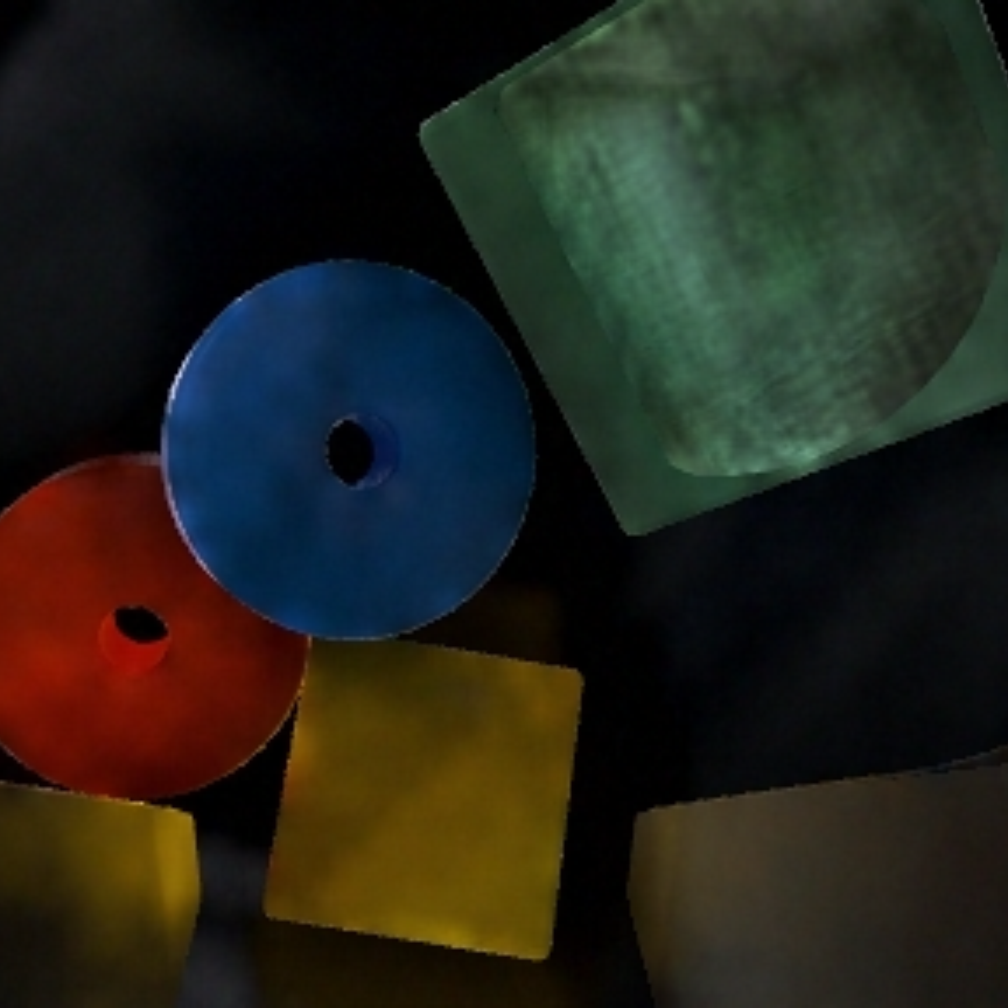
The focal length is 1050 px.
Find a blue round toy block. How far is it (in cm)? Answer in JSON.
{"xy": [442, 397], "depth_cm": 10.1}
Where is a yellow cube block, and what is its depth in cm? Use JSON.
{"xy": [386, 782], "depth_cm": 10.5}
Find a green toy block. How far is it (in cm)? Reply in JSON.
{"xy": [705, 278], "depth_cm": 7.8}
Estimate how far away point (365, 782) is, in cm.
10.5
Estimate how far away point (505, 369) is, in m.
0.10
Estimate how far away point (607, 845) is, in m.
0.12
